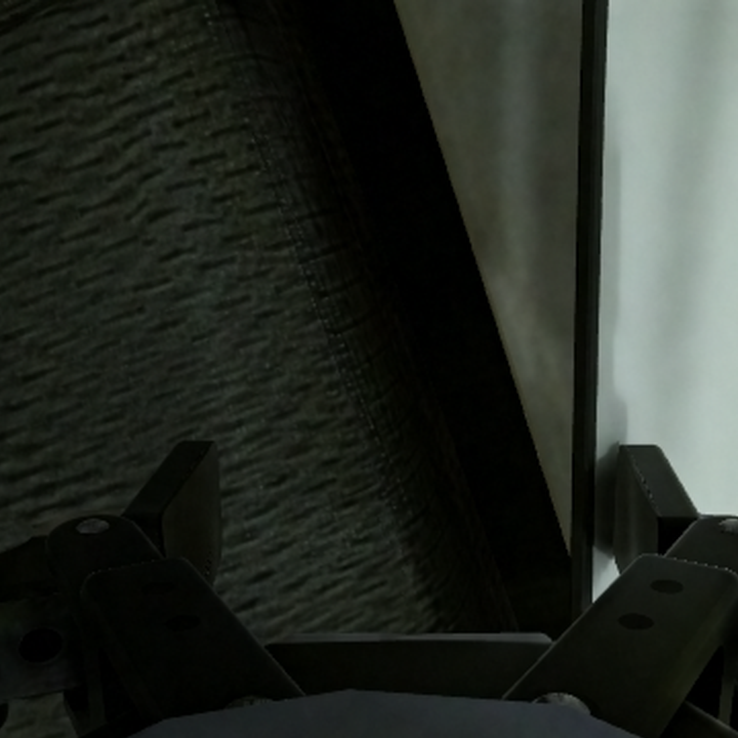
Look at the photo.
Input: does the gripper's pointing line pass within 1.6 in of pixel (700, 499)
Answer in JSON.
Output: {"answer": false}
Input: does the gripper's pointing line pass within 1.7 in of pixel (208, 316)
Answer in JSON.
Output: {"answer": false}
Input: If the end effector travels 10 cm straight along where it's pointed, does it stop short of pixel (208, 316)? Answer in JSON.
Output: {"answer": true}
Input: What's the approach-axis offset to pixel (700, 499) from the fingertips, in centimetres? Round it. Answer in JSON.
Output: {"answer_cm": 5}
